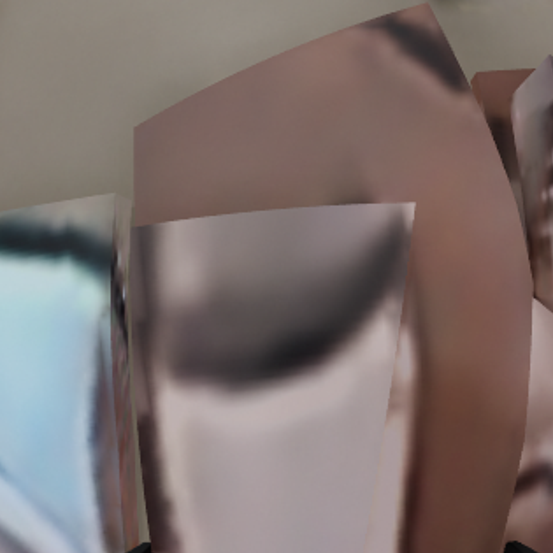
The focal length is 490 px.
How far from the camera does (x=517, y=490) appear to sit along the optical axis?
0.098 meters

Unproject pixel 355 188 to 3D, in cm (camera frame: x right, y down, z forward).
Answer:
(1.5, -1.7, 9.4)

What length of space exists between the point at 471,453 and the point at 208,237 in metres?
0.065

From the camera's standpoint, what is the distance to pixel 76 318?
0.354 ft

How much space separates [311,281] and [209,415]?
0.026 metres

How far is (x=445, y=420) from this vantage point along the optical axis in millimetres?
89

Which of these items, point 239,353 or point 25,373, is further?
point 25,373

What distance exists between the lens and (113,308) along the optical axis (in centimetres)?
10.9

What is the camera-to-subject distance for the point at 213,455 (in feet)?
0.245

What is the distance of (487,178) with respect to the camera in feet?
0.298

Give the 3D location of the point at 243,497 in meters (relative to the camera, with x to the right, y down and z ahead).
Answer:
(-0.006, 0.036, 0.074)

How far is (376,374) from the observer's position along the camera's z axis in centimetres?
7.3

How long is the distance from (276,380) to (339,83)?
0.200ft

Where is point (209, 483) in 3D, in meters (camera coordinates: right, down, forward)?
(-0.011, 0.033, 0.074)

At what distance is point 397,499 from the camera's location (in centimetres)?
8.9

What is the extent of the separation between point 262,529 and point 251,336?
0.105 ft

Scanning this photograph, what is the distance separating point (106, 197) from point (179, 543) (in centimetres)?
7.6

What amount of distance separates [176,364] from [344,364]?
27mm

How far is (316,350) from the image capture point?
0.074 m
